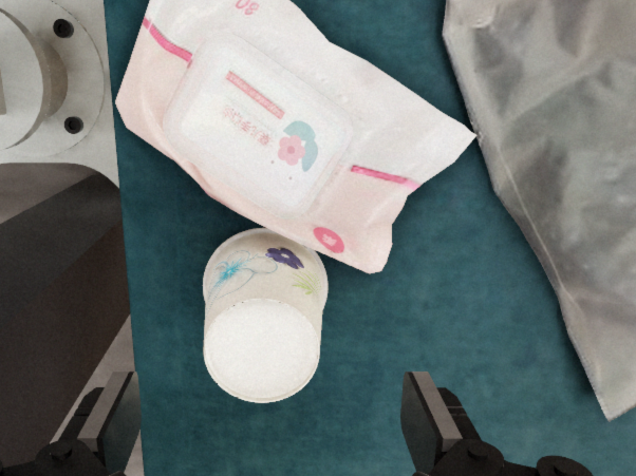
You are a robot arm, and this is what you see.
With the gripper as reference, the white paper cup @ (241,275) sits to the left.
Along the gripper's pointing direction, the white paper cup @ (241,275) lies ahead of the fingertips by 8.7 cm.
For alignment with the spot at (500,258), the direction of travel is right.
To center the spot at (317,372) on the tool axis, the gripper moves 2.8 cm right and 7.6 cm down.
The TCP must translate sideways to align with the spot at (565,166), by 13.5 cm right.
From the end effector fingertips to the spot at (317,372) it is 16.3 cm.
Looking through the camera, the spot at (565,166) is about 25.6 cm away.
